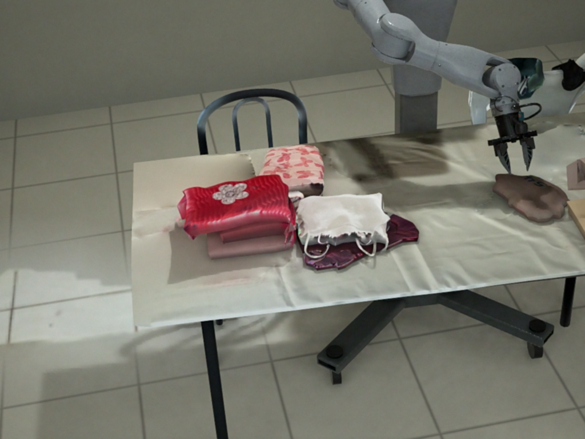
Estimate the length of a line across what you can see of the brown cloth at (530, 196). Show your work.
Actual size ~ 21.8 cm
Endpoints: (495, 181), (564, 212)
Size in pixels = sqrt((564 - 495)**2 + (212 - 181)**2) = 76 px
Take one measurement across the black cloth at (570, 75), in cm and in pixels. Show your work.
Actual size ~ 8.6 cm
Endpoints: (563, 63), (578, 86)
Size in pixels = sqrt((578 - 563)**2 + (86 - 63)**2) = 27 px
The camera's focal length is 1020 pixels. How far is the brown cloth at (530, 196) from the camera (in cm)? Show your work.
Depth = focal length * actual size / size in pixels = 1020 * 21.8 / 76 = 292.6 cm
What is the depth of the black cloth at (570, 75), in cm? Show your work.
Depth = focal length * actual size / size in pixels = 1020 * 8.6 / 27 = 324.9 cm
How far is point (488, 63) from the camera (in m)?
2.797
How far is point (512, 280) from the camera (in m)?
2.568
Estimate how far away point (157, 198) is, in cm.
295.3
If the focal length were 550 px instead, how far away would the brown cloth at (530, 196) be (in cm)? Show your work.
Depth = focal length * actual size / size in pixels = 550 * 21.8 / 76 = 157.8 cm
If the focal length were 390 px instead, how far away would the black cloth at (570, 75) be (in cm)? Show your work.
Depth = focal length * actual size / size in pixels = 390 * 8.6 / 27 = 124.2 cm
